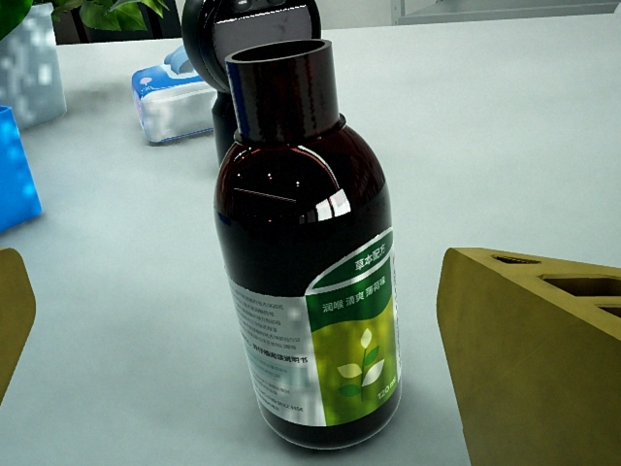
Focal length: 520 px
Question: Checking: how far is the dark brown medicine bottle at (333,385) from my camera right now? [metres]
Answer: roughly 0.141 m

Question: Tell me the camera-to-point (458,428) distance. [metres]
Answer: roughly 0.160 m

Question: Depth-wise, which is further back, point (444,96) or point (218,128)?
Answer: point (444,96)

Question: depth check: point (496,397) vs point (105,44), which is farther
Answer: point (105,44)

